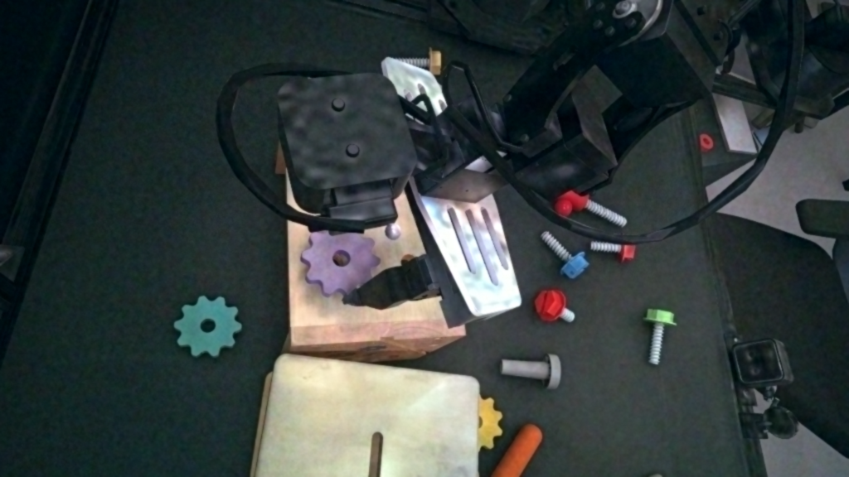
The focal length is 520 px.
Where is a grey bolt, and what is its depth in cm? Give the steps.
Position in the image: (547, 368)
Edges: (500, 371), (561, 371)
Apparent size = 561 - 500 = 61 px
Real size ≈ 5.8 cm
Distance from the camera = focal length · real size / apparent size = 520 · 5.8 / 61 = 49.4 cm
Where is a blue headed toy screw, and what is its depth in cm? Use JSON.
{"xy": [574, 262], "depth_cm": 55.9}
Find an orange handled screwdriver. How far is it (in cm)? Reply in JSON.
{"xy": [525, 436], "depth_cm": 48.1}
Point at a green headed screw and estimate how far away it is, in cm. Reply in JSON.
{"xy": [660, 320], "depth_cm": 56.3}
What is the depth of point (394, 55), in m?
0.623
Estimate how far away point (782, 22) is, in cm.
81.8
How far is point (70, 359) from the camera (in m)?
0.409
